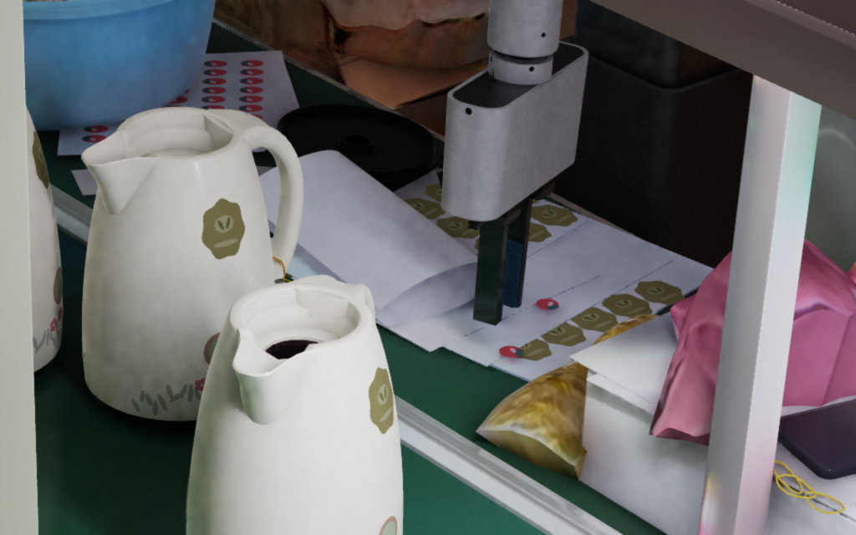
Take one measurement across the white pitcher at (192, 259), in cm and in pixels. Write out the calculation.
Actual size ≈ 23.2 cm
Edge pixels: (192, 107), (193, 427)
Size in the image = sqrt((193 - 192)^2 + (427 - 107)^2) = 320 px
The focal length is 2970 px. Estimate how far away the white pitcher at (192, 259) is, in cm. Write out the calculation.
Depth = focal length * actual size / size in the image = 2970 * 23.2 / 320 = 215.3 cm
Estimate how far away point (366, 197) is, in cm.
240.1
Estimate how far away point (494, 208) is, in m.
2.120
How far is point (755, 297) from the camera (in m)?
1.856
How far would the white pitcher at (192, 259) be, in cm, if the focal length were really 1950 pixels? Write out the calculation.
Depth = focal length * actual size / size in the image = 1950 * 23.2 / 320 = 141.4 cm
